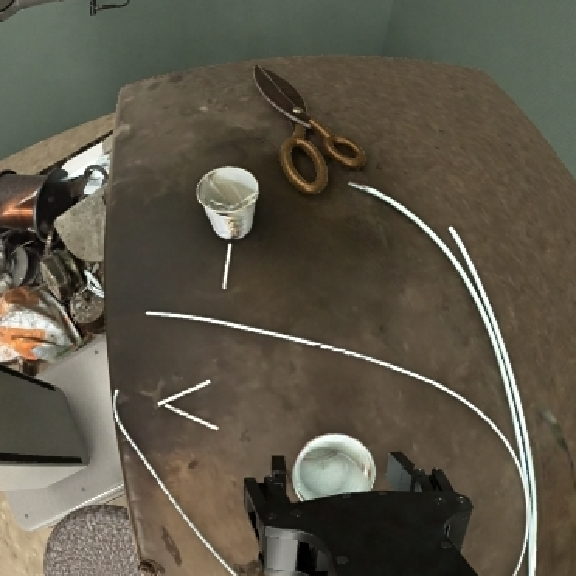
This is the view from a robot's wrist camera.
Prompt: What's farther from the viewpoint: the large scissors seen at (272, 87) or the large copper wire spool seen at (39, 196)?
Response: My answer is the large copper wire spool.

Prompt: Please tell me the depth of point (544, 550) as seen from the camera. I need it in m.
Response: Somewhere near 0.204 m.

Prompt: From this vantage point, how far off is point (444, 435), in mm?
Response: Roughly 253 mm from the viewpoint.

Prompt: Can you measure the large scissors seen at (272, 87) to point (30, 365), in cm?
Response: The distance is about 118.3 cm.

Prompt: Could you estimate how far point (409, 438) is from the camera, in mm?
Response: Roughly 252 mm from the viewpoint.

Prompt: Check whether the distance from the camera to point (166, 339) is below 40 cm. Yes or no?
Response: yes

